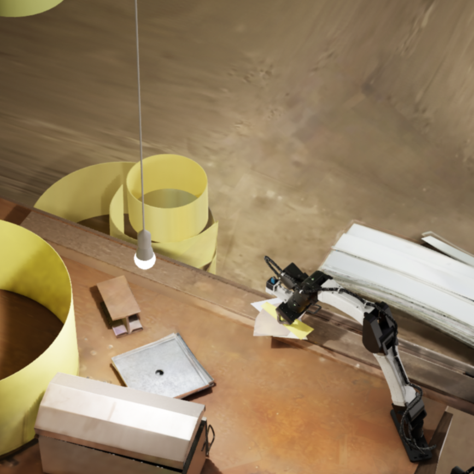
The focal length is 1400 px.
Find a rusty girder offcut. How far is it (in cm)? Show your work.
Pixel: (126, 317)
Edge pixels: (107, 279), (132, 333)
Size in pixels = √((132 − 107)² + (333 − 279)²) = 60 px
Real size ≈ 19.5 cm
Depth = focal length × real size / size in pixels = 1400 × 19.5 / 60 = 455.0 cm
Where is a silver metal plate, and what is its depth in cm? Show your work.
Pixel: (167, 351)
Edge pixels: (125, 385), (193, 359)
Size in pixels = √((193 − 125)² + (385 − 359)²) = 73 px
Real size ≈ 23.4 cm
Depth = focal length × real size / size in pixels = 1400 × 23.4 / 73 = 448.8 cm
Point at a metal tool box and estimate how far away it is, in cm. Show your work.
Pixel: (151, 453)
Edge pixels: (37, 414), (204, 460)
Size in pixels = √((204 − 37)² + (460 − 414)²) = 173 px
Real size ≈ 51.3 cm
Depth = focal length × real size / size in pixels = 1400 × 51.3 / 173 = 415.1 cm
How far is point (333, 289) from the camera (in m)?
4.12
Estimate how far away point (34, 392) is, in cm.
414.3
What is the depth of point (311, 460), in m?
4.21
